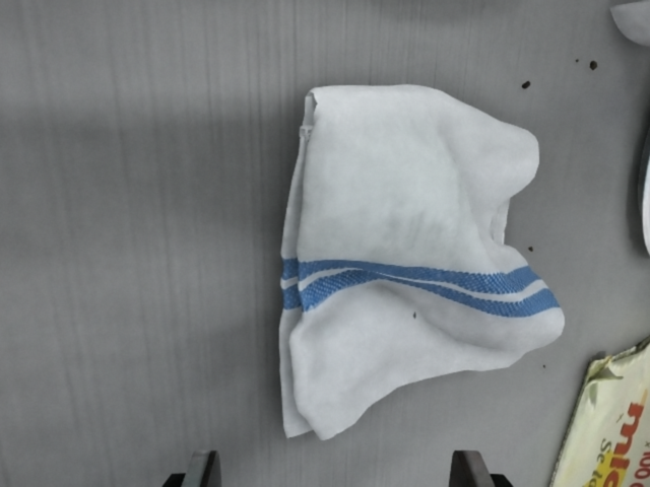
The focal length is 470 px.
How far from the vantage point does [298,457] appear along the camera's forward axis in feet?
0.821

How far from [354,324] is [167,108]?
11.8 centimetres

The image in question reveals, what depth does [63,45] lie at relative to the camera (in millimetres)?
139

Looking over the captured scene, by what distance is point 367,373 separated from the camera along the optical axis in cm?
21.5

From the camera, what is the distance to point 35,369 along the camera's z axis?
0.524ft

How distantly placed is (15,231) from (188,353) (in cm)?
8.0

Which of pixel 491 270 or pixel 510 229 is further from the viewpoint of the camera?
pixel 510 229

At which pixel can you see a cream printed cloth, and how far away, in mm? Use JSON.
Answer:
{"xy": [645, 409], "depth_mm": 593}

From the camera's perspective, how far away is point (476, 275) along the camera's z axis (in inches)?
7.74

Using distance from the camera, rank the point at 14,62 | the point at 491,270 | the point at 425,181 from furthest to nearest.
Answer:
the point at 491,270
the point at 425,181
the point at 14,62

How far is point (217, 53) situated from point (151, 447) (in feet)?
0.530

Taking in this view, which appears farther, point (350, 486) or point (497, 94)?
point (350, 486)

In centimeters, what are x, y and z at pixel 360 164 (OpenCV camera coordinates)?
(1.2, -2.7, 16.0)

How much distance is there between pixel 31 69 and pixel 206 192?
0.067 m

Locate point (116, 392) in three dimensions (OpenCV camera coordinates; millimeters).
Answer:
(-81, 58, 180)

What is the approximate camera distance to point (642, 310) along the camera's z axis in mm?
504

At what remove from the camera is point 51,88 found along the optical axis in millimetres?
141

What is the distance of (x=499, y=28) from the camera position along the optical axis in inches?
9.88

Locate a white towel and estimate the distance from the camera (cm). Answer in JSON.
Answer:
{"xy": [377, 194], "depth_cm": 16.2}
